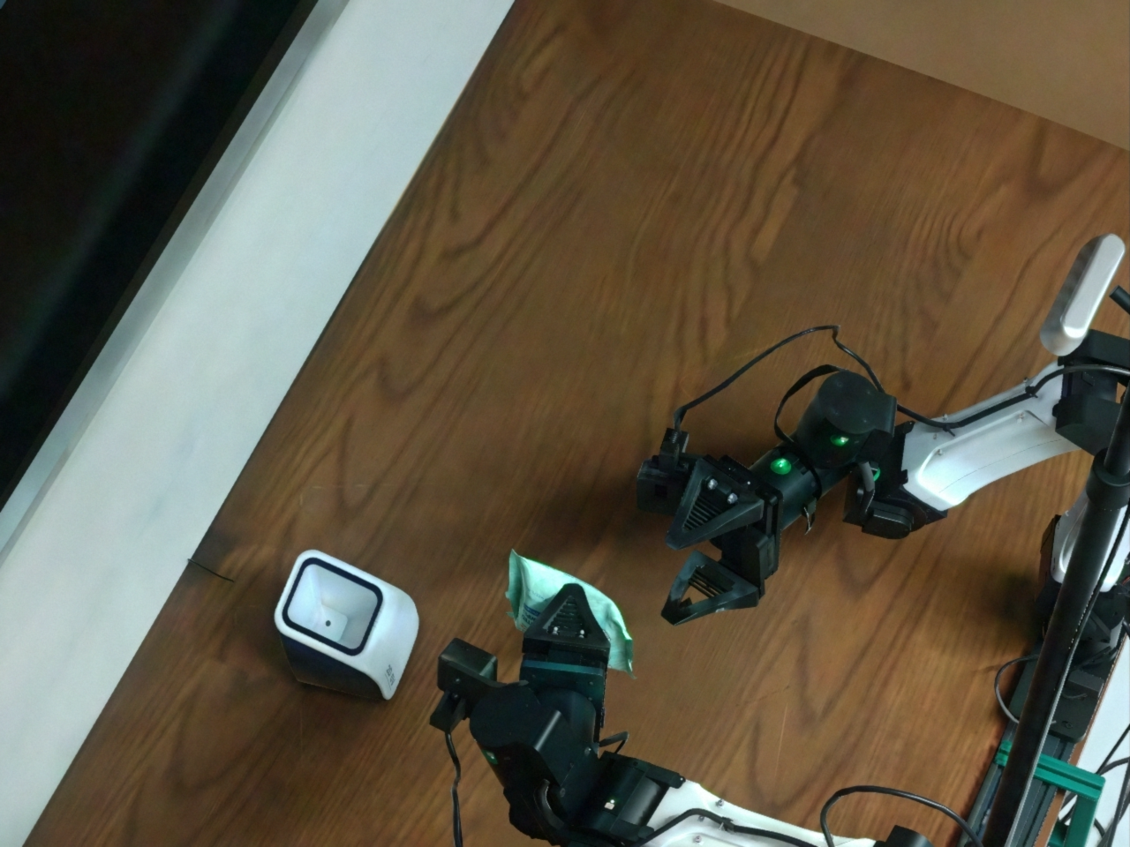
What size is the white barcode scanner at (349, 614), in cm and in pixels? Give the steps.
Actual size ≈ 10.9 cm
Endpoints: (320, 686), (367, 572)
Apparent size = √((367 − 320)² + (686 − 572)²) = 123 px
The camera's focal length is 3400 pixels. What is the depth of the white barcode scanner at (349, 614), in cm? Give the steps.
Depth = focal length × actual size / apparent size = 3400 × 10.9 / 123 = 301.3 cm
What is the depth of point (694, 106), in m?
3.366
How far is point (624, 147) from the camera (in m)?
3.339
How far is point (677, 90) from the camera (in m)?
3.377
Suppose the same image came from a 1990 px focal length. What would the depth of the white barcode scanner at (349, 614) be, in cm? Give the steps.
Depth = focal length × actual size / apparent size = 1990 × 10.9 / 123 = 176.3 cm
